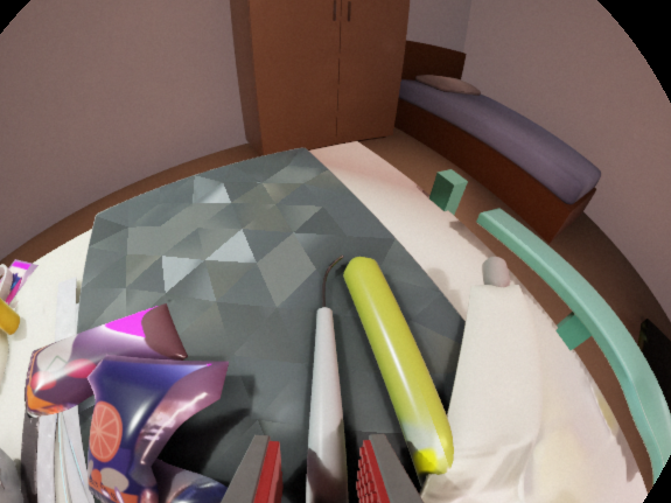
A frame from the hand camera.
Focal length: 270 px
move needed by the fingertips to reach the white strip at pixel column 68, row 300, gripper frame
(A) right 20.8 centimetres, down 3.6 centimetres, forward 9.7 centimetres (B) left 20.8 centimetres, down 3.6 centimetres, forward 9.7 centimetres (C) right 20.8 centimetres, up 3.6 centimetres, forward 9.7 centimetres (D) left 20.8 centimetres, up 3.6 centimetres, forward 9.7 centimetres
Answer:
(D)
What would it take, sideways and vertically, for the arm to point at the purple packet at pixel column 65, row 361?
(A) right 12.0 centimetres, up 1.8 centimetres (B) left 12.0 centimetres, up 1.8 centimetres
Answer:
(B)
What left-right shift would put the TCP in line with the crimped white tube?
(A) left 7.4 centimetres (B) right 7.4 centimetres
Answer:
(B)
